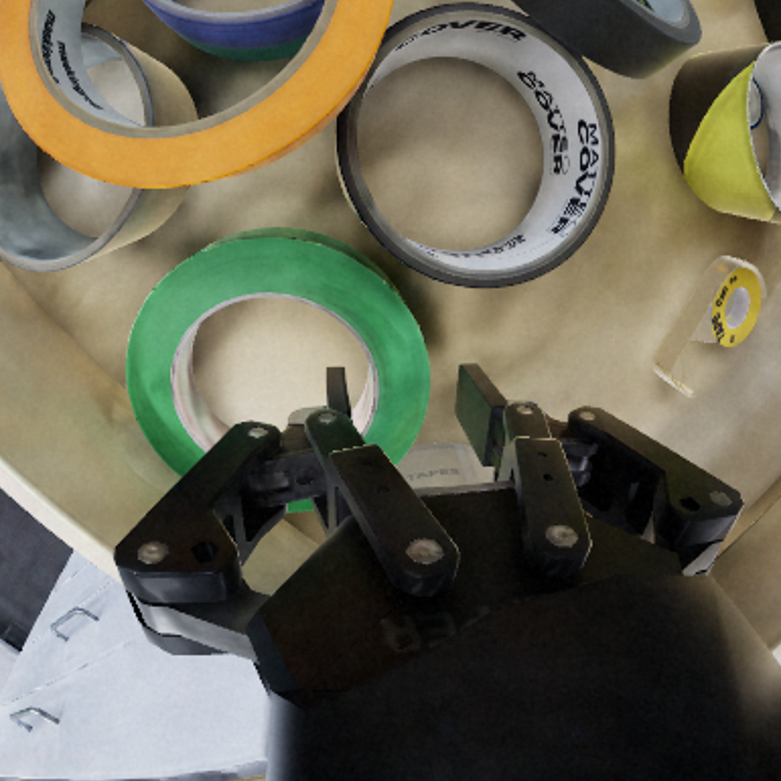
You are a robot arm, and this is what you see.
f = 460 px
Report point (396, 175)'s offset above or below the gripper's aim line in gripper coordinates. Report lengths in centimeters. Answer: up: 7.7 centimeters
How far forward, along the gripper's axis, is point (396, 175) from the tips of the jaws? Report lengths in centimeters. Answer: 2.4 centimeters
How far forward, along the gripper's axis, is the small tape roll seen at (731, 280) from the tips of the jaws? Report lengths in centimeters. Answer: 0.8 centimeters
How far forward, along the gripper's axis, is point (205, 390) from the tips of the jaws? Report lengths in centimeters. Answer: 2.7 centimeters
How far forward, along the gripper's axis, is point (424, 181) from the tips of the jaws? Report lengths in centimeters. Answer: 2.4 centimeters
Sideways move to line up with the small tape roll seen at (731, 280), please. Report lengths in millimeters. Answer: right: 169 millimeters
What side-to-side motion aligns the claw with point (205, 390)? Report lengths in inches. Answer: left: 3.2 inches
